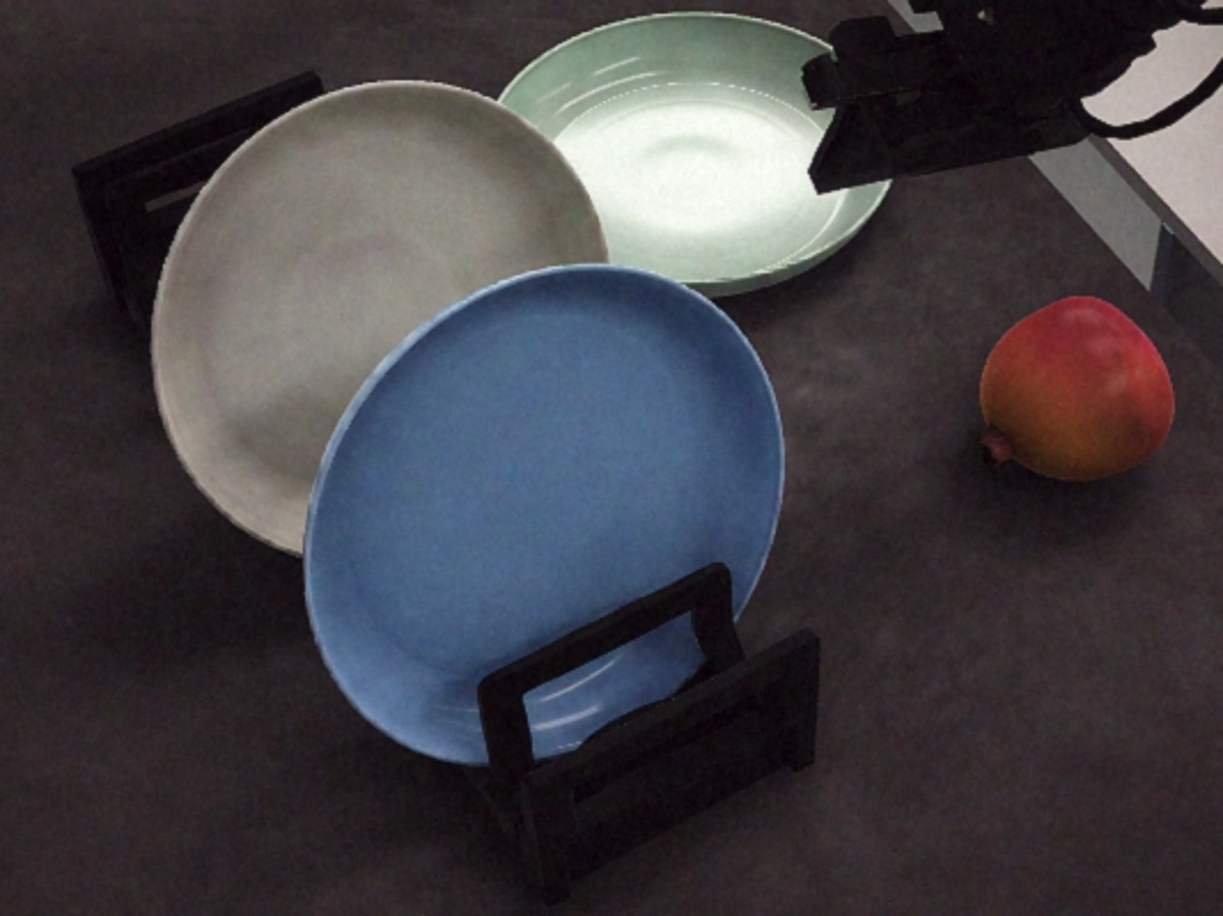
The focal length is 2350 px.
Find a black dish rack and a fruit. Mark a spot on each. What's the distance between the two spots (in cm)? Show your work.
Black dish rack: at (682, 761), depth ≈ 86.5 cm
Fruit: at (1077, 361), depth ≈ 94.7 cm
Difference in the image plane ≈ 22.0 cm
Depth difference = 94.7 - 86.5 = 8.2 cm
Total distance = √(difference in the image plane² + depth difference²) = √(22.0² + 8.2²) = 23.5 cm
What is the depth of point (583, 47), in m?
1.17
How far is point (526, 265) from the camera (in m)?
0.98
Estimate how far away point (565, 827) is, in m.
0.84
